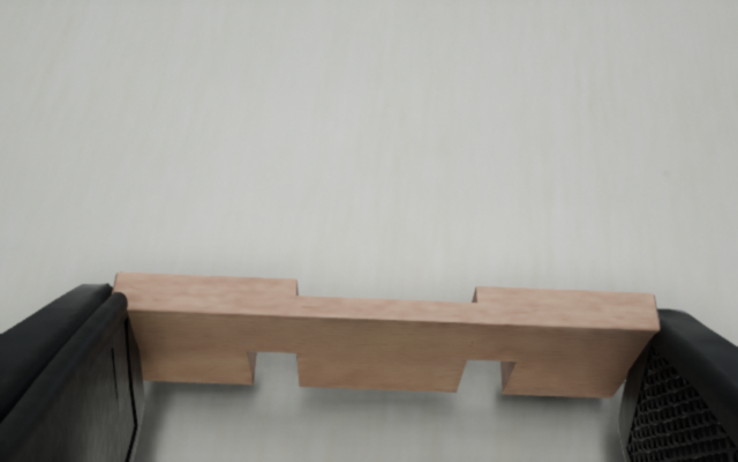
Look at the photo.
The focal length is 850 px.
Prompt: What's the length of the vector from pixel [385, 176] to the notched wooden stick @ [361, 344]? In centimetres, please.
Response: 5.1

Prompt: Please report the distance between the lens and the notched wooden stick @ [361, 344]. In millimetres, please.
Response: 120

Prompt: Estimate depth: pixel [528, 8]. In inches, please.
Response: 7.4

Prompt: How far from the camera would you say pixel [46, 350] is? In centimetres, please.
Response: 9.6

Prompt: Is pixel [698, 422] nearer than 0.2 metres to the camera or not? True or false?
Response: true

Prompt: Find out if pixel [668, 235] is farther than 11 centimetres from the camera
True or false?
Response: true

